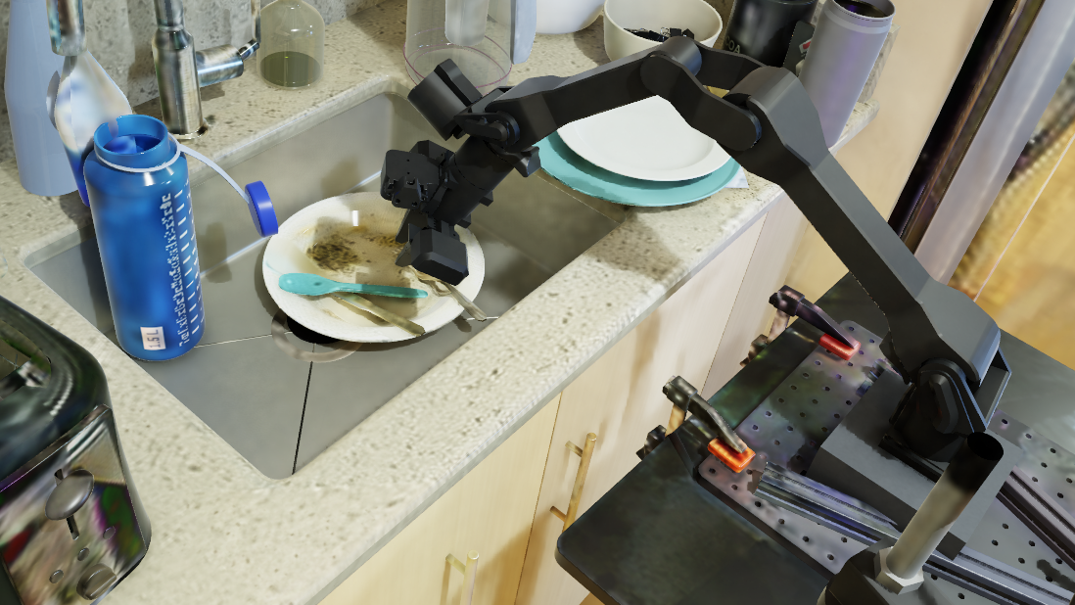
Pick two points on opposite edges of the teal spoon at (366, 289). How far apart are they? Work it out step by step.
Actual span ≈ 17.8 cm
Edges: (279, 281), (427, 296)
Span in pixels = √((427 - 279)² + (296 - 281)²) = 149 px
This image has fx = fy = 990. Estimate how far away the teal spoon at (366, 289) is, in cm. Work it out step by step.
Distance from the camera = focal length · actual span / span in pixels = 990 · 17.8 / 149 = 118.3 cm
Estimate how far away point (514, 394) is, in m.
0.91
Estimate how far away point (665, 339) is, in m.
1.23
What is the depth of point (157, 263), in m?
1.00
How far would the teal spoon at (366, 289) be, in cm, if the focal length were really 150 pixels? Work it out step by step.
Distance from the camera = focal length · actual span / span in pixels = 150 · 17.8 / 149 = 17.9 cm
